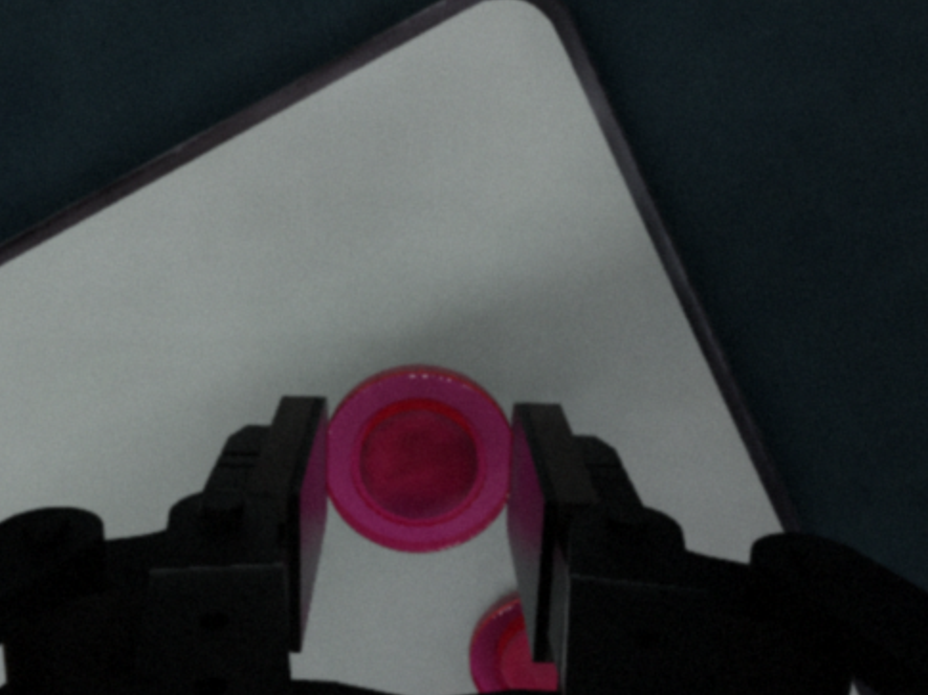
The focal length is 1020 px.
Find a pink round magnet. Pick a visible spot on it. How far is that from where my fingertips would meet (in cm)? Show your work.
Where the fingertips would meet: at (418, 475), depth ≈ 15.3 cm
Pink round magnet: at (423, 425), depth ≈ 15.3 cm
Ahead = object depth - fingertip depth = 15.3 - 15.3 = 0.0 cm
Right of the fingertips ≈ 0.1 cm
Down from the fingertips ≈ -0.7 cm
Total distance = sqrt(ahead^2 + right^2 + down^2) = sqrt(0.0^2 + 0.1^2 + (-0.7)^2) = 0.7 cm
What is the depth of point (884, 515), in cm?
20.0
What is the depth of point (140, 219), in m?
0.184
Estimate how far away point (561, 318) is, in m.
0.186
